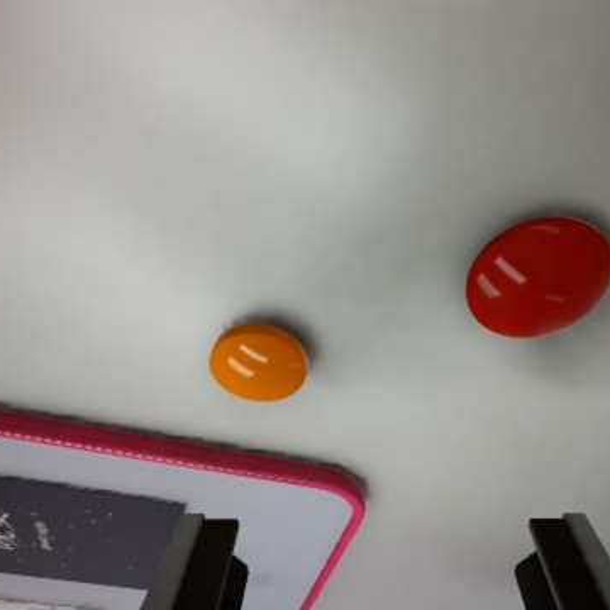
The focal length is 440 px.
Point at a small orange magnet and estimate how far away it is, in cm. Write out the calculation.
Pixel: (265, 348)
Opposite edges: (208, 362), (306, 362)
Size in the image = 306 − 208 = 98 px
True size ≈ 3.0 cm
Distance = focal length × true size / size in the image = 440 × 3.0 / 98 = 13.5 cm
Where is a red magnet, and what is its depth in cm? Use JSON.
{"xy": [541, 287], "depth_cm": 11.3}
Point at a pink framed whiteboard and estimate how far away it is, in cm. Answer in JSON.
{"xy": [277, 543], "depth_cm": 20.2}
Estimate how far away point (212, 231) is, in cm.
11.5
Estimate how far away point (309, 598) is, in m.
0.237
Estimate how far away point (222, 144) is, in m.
0.102
